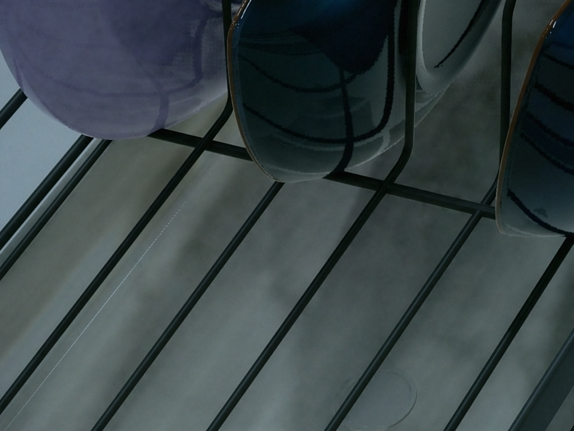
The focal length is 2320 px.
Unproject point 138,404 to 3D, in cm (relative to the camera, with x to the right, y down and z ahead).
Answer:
(-4.3, 5.5, 67.5)

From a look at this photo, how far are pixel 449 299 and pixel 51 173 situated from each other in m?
0.122

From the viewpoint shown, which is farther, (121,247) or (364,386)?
(121,247)

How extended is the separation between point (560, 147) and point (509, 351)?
0.123m

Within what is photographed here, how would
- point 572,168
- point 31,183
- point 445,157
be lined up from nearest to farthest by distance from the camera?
point 572,168 < point 445,157 < point 31,183

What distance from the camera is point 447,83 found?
2.172 feet

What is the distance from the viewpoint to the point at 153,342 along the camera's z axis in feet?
2.269

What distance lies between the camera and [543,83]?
1.727 ft

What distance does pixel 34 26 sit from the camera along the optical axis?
60.3 cm

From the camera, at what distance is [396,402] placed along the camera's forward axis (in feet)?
2.137

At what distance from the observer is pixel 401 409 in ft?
2.129

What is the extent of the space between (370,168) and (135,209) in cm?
7.4

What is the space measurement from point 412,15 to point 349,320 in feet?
0.371

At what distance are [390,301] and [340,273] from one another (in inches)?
0.82

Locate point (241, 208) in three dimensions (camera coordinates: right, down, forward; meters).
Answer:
(-0.014, -0.002, 0.723)

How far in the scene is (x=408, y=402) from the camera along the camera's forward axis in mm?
650

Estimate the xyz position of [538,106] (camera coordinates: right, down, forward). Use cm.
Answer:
(5.8, -2.5, 53.1)

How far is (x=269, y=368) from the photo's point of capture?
673mm

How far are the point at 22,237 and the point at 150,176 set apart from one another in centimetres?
5.6

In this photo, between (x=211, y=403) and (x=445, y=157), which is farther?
(x=445, y=157)

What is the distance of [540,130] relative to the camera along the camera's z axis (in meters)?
0.537

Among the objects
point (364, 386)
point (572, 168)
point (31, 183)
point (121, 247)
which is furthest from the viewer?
point (31, 183)

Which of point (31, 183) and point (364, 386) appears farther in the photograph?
point (31, 183)
